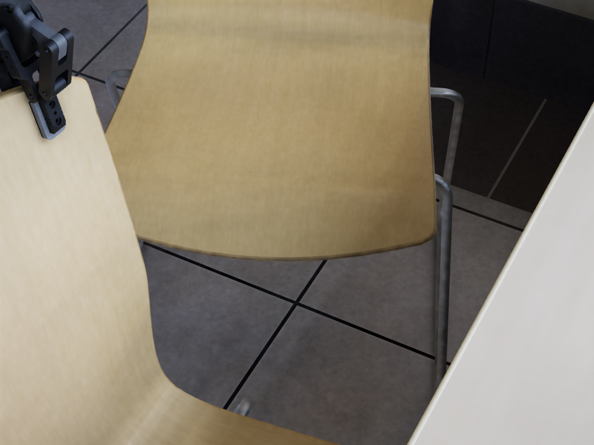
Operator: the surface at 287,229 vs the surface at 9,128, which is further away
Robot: That's the surface at 287,229.
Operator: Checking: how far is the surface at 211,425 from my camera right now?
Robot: I'd estimate 1.24 m.
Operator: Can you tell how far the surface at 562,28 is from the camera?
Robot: The surface at 562,28 sits about 2.11 m away.
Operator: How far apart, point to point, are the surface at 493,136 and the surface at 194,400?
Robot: I'd say 1.05 m.
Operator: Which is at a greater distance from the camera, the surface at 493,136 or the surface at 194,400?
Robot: That's the surface at 493,136.
